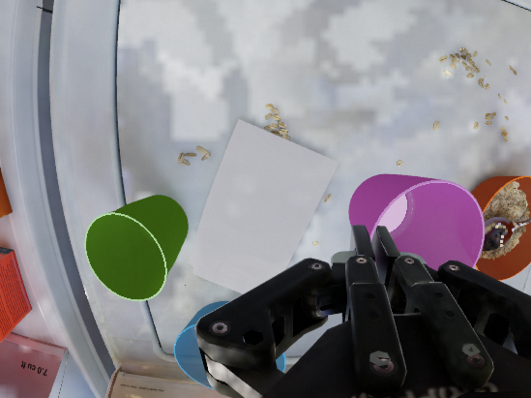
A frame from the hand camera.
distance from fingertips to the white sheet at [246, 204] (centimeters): 15.1
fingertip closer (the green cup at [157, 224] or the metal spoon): green cup
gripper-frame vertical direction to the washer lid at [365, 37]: up
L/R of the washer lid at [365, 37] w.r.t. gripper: right
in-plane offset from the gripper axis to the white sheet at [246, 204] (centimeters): 9.2 left / 2.1 down
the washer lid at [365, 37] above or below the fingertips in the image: above
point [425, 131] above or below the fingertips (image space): above
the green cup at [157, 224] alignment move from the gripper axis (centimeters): 14.9 left / 1.2 down
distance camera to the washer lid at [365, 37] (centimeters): 25.5
